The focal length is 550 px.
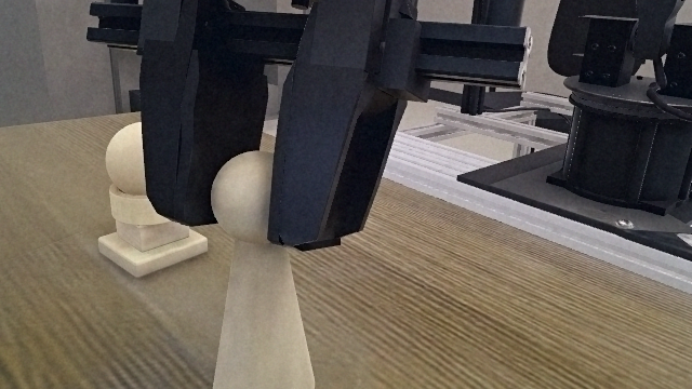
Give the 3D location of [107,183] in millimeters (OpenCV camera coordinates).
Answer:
(-180, -9, 417)

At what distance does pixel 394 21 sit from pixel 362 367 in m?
0.166

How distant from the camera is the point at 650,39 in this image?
377mm

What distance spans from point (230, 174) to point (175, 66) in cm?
2.4

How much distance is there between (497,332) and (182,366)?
142mm

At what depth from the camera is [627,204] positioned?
1.276ft

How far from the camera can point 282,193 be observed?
10.3cm

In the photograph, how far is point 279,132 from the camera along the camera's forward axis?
0.103m

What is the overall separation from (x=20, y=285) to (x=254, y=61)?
0.224 metres

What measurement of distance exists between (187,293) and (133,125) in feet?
0.298

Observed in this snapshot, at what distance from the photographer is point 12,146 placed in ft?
1.615

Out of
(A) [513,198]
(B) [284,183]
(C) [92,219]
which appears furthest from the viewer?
(A) [513,198]

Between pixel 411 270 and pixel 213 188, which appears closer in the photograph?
pixel 213 188

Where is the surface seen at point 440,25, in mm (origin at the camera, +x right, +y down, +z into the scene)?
(17, -30, 99)

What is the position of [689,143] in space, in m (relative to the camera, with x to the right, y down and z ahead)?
(0.235, -0.035, 0.379)

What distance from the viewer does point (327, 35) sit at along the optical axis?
98mm

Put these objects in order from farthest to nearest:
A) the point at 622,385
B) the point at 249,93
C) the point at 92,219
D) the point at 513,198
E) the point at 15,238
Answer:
the point at 513,198
the point at 92,219
the point at 15,238
the point at 622,385
the point at 249,93

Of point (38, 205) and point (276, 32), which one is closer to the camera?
point (276, 32)

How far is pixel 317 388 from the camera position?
0.217 metres

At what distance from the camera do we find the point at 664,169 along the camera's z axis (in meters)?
0.380

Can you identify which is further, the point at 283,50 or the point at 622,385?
the point at 622,385

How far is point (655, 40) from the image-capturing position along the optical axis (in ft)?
1.231

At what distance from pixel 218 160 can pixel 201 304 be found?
0.546 ft
